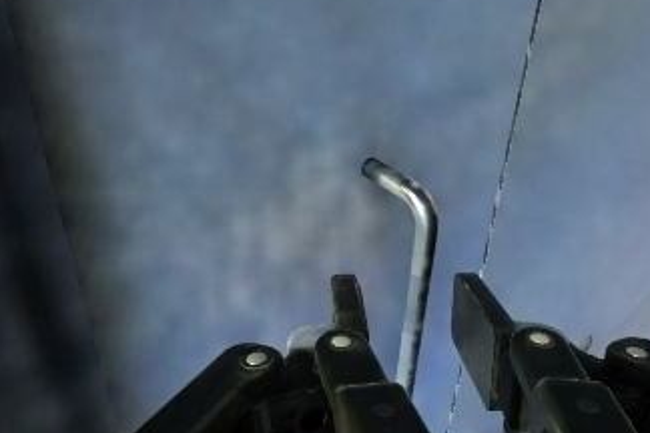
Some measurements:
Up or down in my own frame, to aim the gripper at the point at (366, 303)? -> down
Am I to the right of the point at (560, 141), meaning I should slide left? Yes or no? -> no
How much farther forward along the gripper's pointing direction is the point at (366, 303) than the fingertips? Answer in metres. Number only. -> 0.035
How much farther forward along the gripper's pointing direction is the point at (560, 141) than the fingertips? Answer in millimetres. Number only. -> 98
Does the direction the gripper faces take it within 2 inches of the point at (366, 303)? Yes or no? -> yes
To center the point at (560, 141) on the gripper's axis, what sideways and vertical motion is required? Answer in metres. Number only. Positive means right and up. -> 0.091, 0.034
